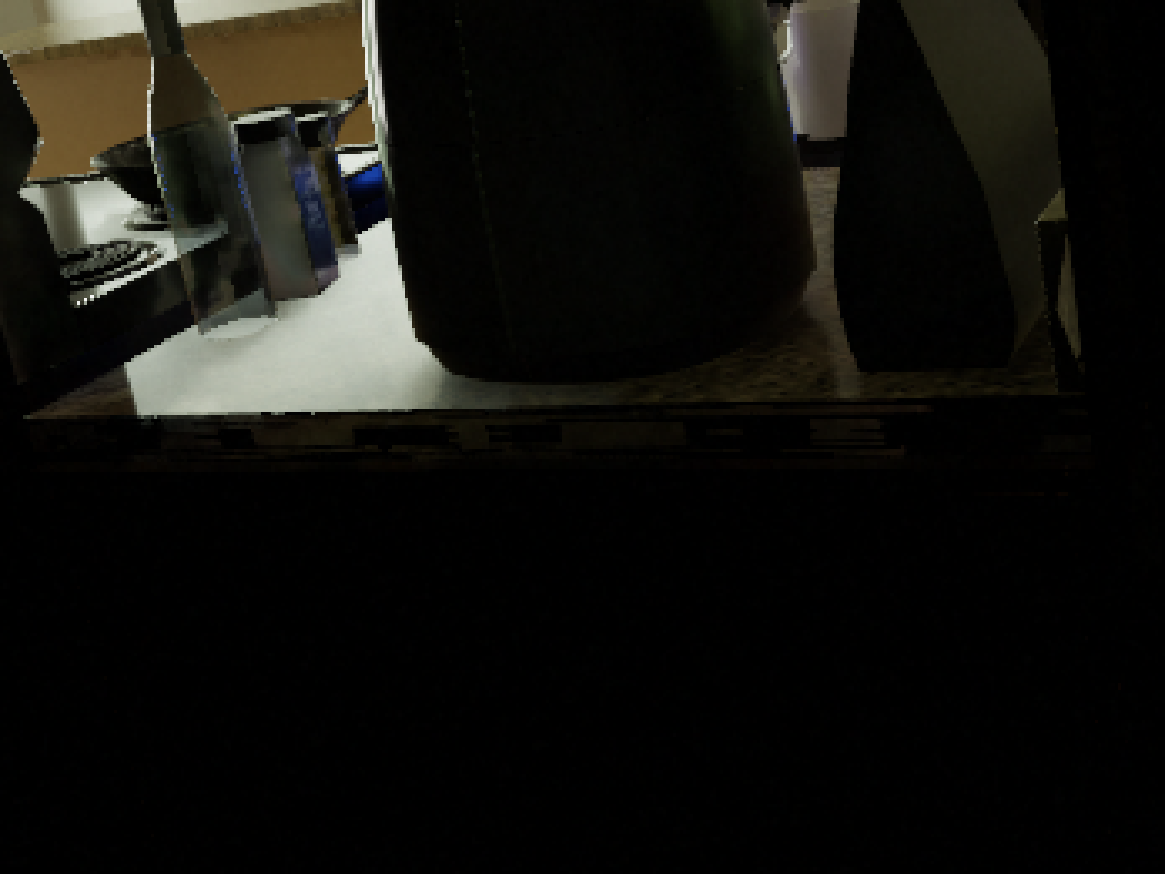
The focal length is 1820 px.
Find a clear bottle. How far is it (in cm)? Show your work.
Position in the image: (232, 236)
Edges: (170, 54), (240, 337)
Span in the image = √((240 − 170)² + (337 − 54)²) = 292 px
Actual span ≈ 23.8 cm
Depth = focal length × actual span / span in the image = 1820 × 23.8 / 292 = 148.3 cm
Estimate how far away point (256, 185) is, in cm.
157.8
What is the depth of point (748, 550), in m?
1.143
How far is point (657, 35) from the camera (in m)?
1.132
